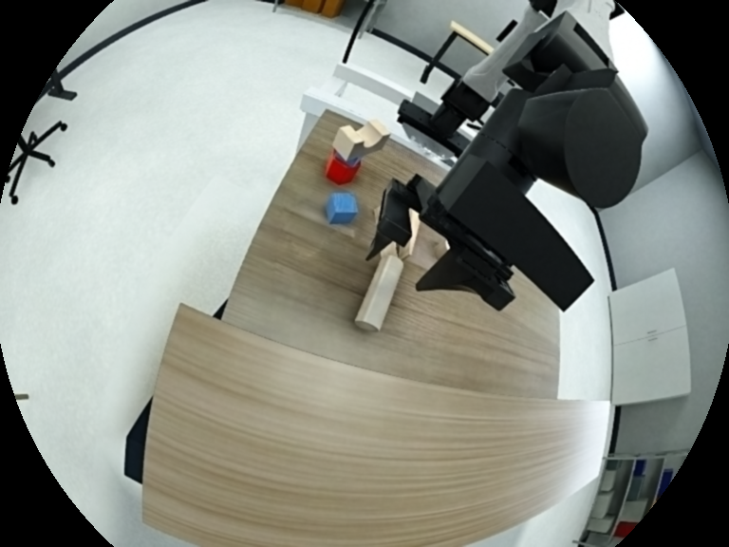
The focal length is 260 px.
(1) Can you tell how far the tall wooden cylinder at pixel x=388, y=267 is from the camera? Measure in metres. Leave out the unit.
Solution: 0.296
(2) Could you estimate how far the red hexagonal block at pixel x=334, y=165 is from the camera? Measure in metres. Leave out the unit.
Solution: 0.315
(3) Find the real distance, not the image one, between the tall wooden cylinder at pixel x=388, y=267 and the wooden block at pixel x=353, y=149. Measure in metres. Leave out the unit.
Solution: 0.140
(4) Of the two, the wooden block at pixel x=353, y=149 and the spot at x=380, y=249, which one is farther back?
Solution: wooden block at pixel x=353, y=149
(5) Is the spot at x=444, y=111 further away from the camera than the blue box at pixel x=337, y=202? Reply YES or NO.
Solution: YES.
